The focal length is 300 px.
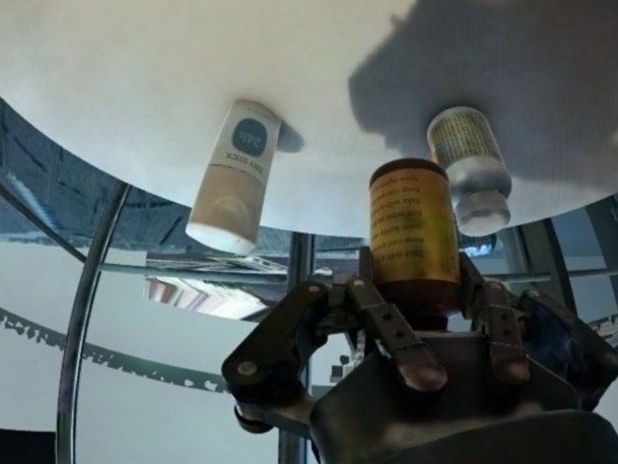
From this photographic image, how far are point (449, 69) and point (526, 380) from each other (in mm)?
204

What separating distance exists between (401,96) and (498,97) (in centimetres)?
8.2

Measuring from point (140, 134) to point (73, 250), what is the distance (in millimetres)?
1065

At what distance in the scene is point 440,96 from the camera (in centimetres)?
20.2

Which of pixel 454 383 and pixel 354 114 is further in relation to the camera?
pixel 354 114

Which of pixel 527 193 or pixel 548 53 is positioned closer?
pixel 548 53

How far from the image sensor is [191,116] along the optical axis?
9.52 inches

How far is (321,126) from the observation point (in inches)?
9.67

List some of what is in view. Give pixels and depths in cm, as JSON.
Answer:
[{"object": "white container", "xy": [254, 143], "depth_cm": 20.7}]

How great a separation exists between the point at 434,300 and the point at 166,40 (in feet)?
0.79

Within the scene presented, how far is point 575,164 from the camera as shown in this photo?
0.23 m

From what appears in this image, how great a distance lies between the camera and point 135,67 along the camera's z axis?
193 millimetres

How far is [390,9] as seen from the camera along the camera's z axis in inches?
5.86

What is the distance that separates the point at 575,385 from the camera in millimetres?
63

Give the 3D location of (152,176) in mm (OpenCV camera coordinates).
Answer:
(-185, -65, 320)

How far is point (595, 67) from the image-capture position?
0.440ft

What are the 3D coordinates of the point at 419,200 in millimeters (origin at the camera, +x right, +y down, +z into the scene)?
(55, -16, 142)

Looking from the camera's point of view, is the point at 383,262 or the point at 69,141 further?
the point at 69,141
